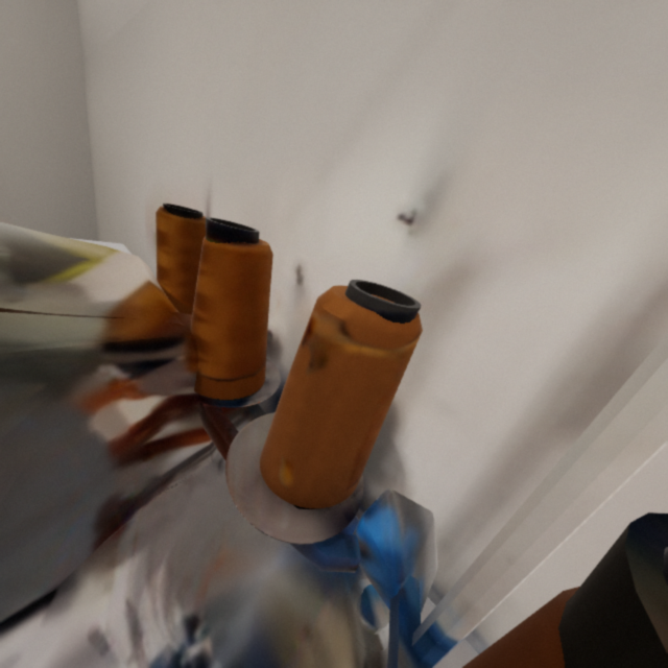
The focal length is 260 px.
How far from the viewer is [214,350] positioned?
19.2cm

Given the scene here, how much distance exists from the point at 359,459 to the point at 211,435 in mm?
136

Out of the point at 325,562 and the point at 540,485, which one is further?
the point at 325,562

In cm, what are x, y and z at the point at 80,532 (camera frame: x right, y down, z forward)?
(-17.2, 13.5, 17.6)

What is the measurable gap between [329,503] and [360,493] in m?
0.03

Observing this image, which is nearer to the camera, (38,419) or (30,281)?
(38,419)

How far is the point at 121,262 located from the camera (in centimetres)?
25.2

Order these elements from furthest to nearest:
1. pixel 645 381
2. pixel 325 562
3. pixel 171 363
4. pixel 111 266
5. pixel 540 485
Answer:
1. pixel 111 266
2. pixel 171 363
3. pixel 325 562
4. pixel 540 485
5. pixel 645 381

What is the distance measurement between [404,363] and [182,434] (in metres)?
0.22

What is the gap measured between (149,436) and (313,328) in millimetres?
193

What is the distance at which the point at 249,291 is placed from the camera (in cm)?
17.5

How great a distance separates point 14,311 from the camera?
0.13 metres

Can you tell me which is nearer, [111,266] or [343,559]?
[343,559]

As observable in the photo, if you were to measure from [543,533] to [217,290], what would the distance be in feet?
0.64

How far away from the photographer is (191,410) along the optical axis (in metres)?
0.23

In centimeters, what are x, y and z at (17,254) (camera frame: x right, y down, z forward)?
(-22.2, -5.6, 18.1)

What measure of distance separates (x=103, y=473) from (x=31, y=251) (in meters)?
0.17

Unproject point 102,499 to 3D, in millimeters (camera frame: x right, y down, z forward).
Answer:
(-168, 120, 188)

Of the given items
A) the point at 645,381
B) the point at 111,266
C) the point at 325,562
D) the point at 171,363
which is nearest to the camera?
the point at 645,381

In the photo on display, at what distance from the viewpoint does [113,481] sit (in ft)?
0.63

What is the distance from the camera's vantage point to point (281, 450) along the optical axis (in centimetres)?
14.1

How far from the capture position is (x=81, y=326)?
5.76 inches

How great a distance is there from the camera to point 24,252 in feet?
0.62
